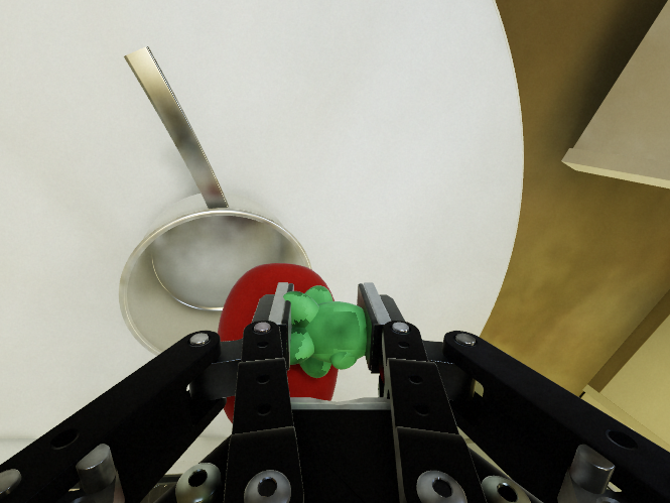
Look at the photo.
Distance of the steel saucepan at (165, 280) from the lens? Tell me briefly.
Maybe 0.290 metres.

i need the depth for point (361, 217)
Tell me briefly.
The camera is 0.346 metres from point (361, 217).

How far back from the lens is point (134, 131)? Tell me briefly.
About 0.235 metres from the camera.

Which lies at the greater depth: point (287, 222) or point (106, 26)? Tell me briefly.
point (287, 222)

Camera-to-point (339, 148) range? Tell me briefly.
It's roughly 0.304 metres from the lens.

Depth estimate for point (667, 52), please. Tell me briefly.
About 1.250 metres.

Give me the range from the camera to point (315, 279). Tell me briefly.
0.183 metres.

